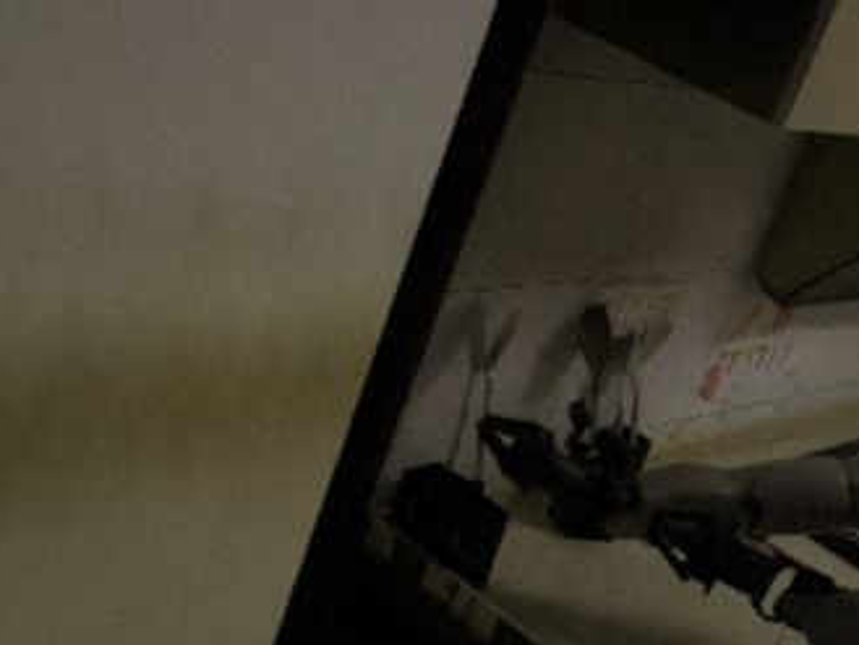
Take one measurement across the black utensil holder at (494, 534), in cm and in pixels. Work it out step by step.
Real span ~ 9.8 cm
Opposite edges: (433, 526), (498, 549)
Apparent span = sqrt((498 - 433)**2 + (549 - 526)**2) = 69 px
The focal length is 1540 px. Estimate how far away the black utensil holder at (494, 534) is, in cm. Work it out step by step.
Distance = focal length * real span / apparent span = 1540 * 9.8 / 69 = 218.7 cm
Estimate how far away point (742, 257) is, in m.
2.59
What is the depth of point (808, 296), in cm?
262.2
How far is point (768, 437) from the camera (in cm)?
306.4
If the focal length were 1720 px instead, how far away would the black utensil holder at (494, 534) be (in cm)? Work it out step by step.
Distance = focal length * real span / apparent span = 1720 * 9.8 / 69 = 244.3 cm
